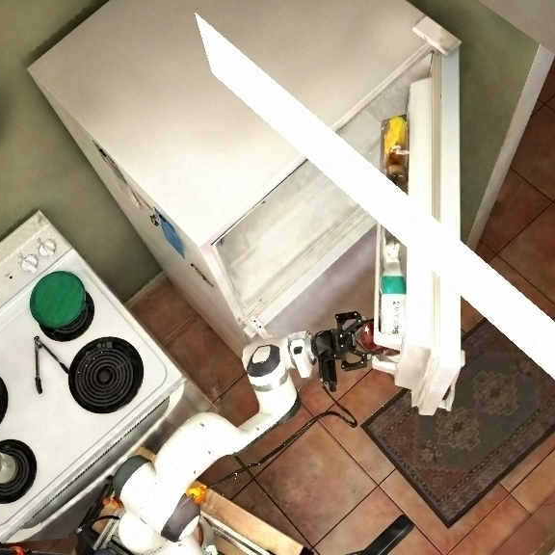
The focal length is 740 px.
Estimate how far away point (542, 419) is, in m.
2.907
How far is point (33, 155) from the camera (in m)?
2.190
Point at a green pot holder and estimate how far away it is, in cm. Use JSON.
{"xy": [47, 305], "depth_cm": 243.1}
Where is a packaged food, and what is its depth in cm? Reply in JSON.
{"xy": [397, 156], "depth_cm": 175.2}
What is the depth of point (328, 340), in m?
1.798
